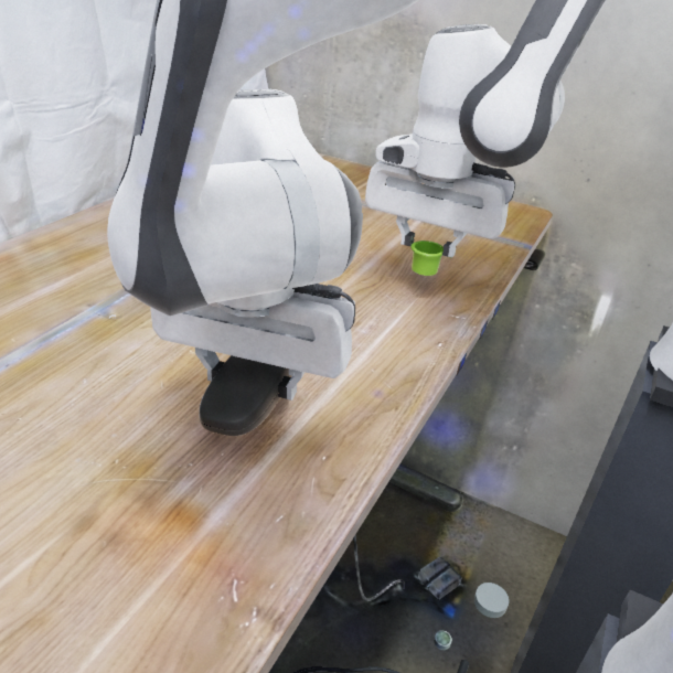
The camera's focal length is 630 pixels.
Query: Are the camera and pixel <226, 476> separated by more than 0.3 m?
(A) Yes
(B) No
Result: (A)
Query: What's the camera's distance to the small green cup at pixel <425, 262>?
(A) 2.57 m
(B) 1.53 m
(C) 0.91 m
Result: (C)
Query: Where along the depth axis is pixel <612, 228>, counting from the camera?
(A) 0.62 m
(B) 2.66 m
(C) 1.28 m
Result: (C)
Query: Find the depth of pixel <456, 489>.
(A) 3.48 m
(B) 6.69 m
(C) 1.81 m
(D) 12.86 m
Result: (C)
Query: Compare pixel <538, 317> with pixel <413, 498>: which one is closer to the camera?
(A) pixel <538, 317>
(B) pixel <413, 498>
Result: (A)
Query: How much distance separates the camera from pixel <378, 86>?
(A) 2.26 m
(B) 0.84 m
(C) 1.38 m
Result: (C)
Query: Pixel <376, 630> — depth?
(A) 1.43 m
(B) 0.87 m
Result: (A)
